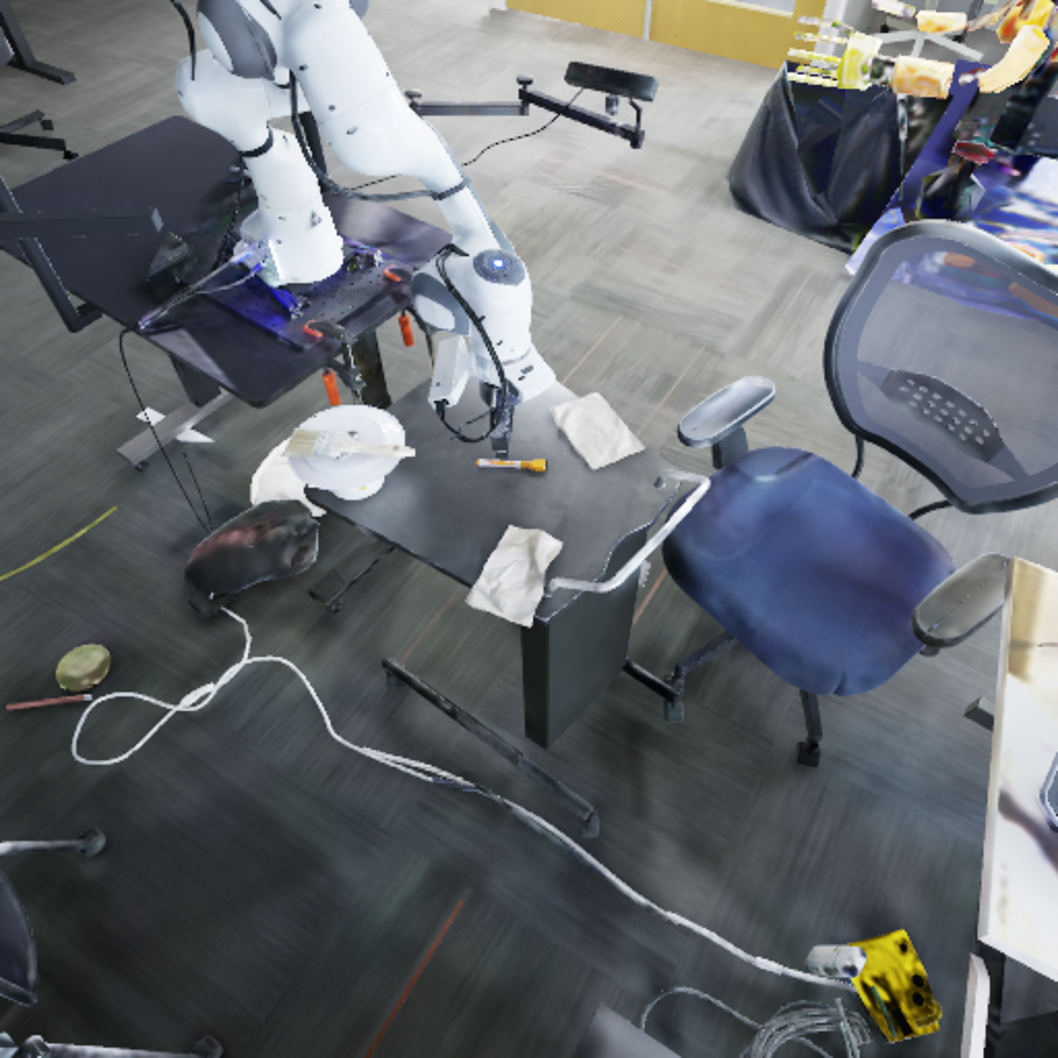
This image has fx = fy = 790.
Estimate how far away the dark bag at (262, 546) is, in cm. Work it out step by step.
Actual size ~ 35.6 cm
Edges: (188, 583), (315, 520)
Size in pixels = sqrt((315 - 188)**2 + (583 - 520)**2) = 142 px
Distance = focal length * actual size / size in pixels = 790 * 35.6 / 142 = 198.1 cm
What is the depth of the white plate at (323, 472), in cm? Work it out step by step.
Actual size ~ 14.9 cm
Edges: (293, 471), (387, 471)
Size in pixels = 387 - 293 = 94 px
Distance = focal length * actual size / size in pixels = 790 * 14.9 / 94 = 125.2 cm
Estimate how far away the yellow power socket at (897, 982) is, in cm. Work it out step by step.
Actual size ~ 13.7 cm
Edges: (857, 1003), (923, 970)
Size in pixels = sqrt((923 - 857)**2 + (1003 - 970)**2) = 74 px
Distance = focal length * actual size / size in pixels = 790 * 13.7 / 74 = 146.3 cm
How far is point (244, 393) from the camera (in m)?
1.369
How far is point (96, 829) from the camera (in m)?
1.638
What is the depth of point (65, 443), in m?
2.383
